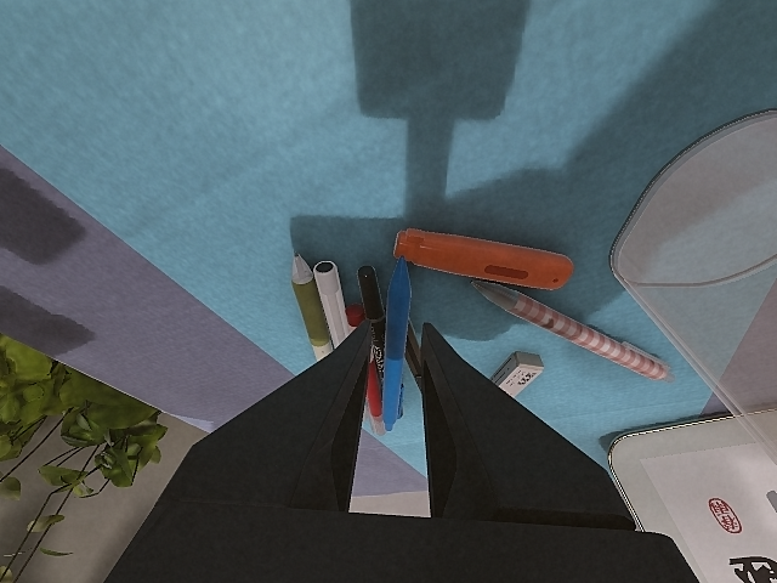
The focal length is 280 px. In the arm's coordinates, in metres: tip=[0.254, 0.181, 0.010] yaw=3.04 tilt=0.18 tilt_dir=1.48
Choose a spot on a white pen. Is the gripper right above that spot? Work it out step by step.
White pen: at (327, 286)
Going straight down, the gripper lands at: (397, 316)
Error right in the image ≈ -0.031 m
Error up in the image ≈ 0.009 m
Image right, in the arm's axes = (cos(yaw), sin(yaw)) = (cos(3.04), sin(3.04)) = (-0.995, 0.101)
Image up, in the arm's axes = (-sin(yaw), cos(yaw)) = (-0.101, -0.995)
Move = error right * image right + error up * image up = -0.031 * (-0.995, 0.101) + 0.009 * (-0.101, -0.995) = (0.030, -0.012) m
New position = tip + move = (0.254, 0.181) + (0.030, -0.012) = (0.284, 0.169) m
Length of the move = sqrt(0.030^2 + (-0.012)^2) = 0.032 m
Lined up (within 0.02 m)? 0.032 >= 0.02, so no
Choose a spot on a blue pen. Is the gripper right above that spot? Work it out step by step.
Blue pen: at (401, 315)
Going straight down, the gripper lands at: (397, 316)
Error right in the image ≈ 0.002 m
Error up in the image ≈ 0.000 m
Image right, in the arm's axes = (cos(yaw), sin(yaw)) = (cos(3.04), sin(3.04)) = (-0.995, 0.101)
Image up, in the arm's axes = (-sin(yaw), cos(yaw)) = (-0.101, -0.995)
Move = error right * image right + error up * image up = 0.002 * (-0.995, 0.101) + 0.000 * (-0.101, -0.995) = (-0.002, 0.000) m
New position = tip + move = (0.254, 0.181) + (-0.002, 0.000) = (0.252, 0.181) m
Length of the move = sqrt((-0.002)^2 + 0.000^2) = 0.002 m
Lined up (within 0.02 m)? 0.002 < 0.02, so yes
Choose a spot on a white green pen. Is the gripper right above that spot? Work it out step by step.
White green pen: at (316, 326)
Going straight down, the gripper lands at: (397, 316)
Error right in the image ≈ -0.040 m
Error up in the image ≈ -0.018 m
Image right, in the arm's axes = (cos(yaw), sin(yaw)) = (cos(3.04), sin(3.04)) = (-0.995, 0.101)
Image up, in the arm's axes = (-sin(yaw), cos(yaw)) = (-0.101, -0.995)
Move = error right * image right + error up * image up = -0.040 * (-0.995, 0.101) + (-0.018) * (-0.101, -0.995) = (0.042, 0.014) m
New position = tip + move = (0.254, 0.181) + (0.042, 0.014) = (0.296, 0.195) m
Length of the move = sqrt(0.042^2 + 0.014^2) = 0.044 m
Lined up (within 0.02 m)? 0.044 >= 0.02, so no
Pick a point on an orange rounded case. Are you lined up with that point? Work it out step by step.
Orange rounded case: at (532, 261)
Going straight down, the gripper lands at: (397, 316)
Error right in the image ≈ 0.051 m
Error up in the image ≈ 0.027 m
Image right, in the arm's axes = (cos(yaw), sin(yaw)) = (cos(3.04), sin(3.04)) = (-0.995, 0.101)
Image up, in the arm's axes = (-sin(yaw), cos(yaw)) = (-0.101, -0.995)
Move = error right * image right + error up * image up = 0.051 * (-0.995, 0.101) + 0.027 * (-0.101, -0.995) = (-0.053, -0.022) m
New position = tip + move = (0.254, 0.181) + (-0.053, -0.022) = (0.201, 0.159) m
Length of the move = sqrt((-0.053)^2 + (-0.022)^2) = 0.057 m
Lined up (within 0.02 m)? 0.057 >= 0.02, so no
